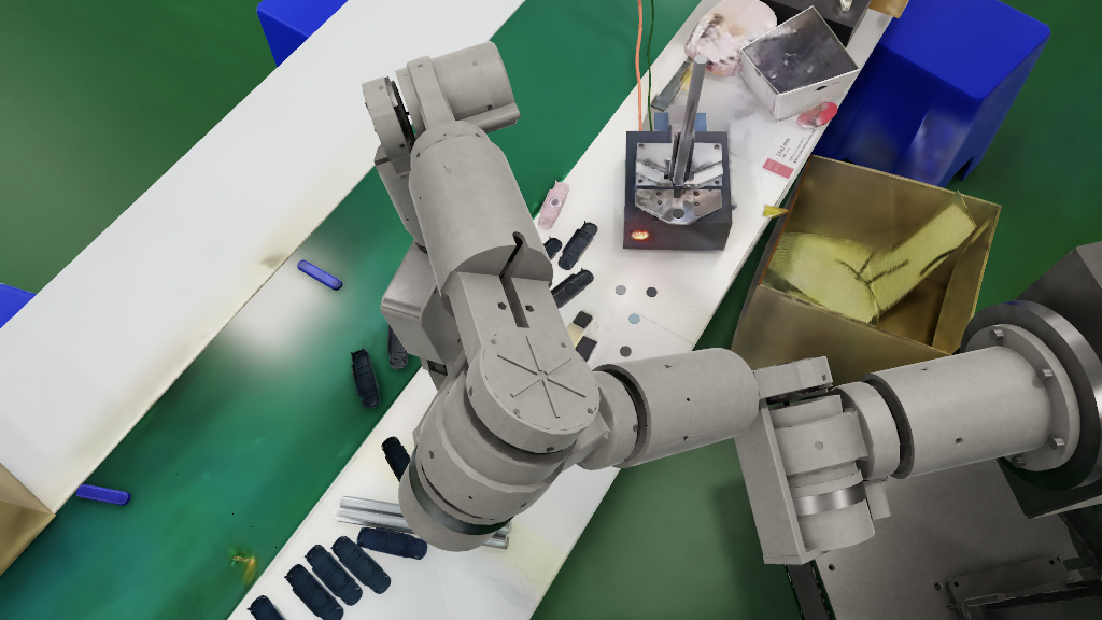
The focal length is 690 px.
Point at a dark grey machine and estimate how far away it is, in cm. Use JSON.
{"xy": [679, 135], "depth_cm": 90.7}
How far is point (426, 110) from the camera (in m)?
0.50
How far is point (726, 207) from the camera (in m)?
0.97
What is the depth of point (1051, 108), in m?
1.95
